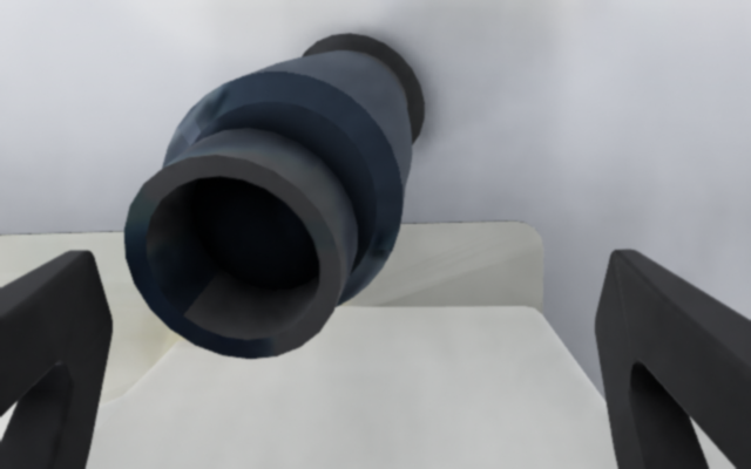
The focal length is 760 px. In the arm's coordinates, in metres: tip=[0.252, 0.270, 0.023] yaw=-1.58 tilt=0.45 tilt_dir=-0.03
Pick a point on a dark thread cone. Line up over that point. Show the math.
Dark thread cone: at (269, 150)
Where the gripper would land: (354, 266)
Gap right in the picture: about -0.011 m
Gap up in the picture: about 0.019 m
Picture right, in the arm's axes = (cos(yaw), sin(yaw)) = (cos(-1.58), sin(-1.58)) = (-0.009, -1.000)
Picture up, in the arm's axes = (-sin(yaw), cos(yaw)) = (1.000, -0.009)
Move = gap right * picture right + gap up * picture up = -0.011 * (-0.009, -1.000) + 0.019 * (1.000, -0.009) = (0.019, 0.011) m
New position = tip + move = (0.252, 0.270) + (0.019, 0.011) = (0.271, 0.281) m
Length of the move = sqrt(0.019^2 + 0.011^2) = 0.022 m
Lined up already (within 0.02 m)? 0.022 >= 0.02, so no
